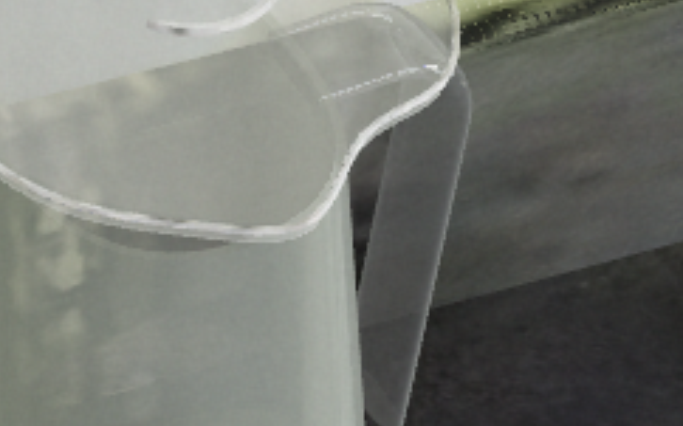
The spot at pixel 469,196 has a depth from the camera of 1.34 m.
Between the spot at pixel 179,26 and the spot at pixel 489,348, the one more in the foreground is the spot at pixel 179,26.
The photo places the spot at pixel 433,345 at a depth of 1.36 m.
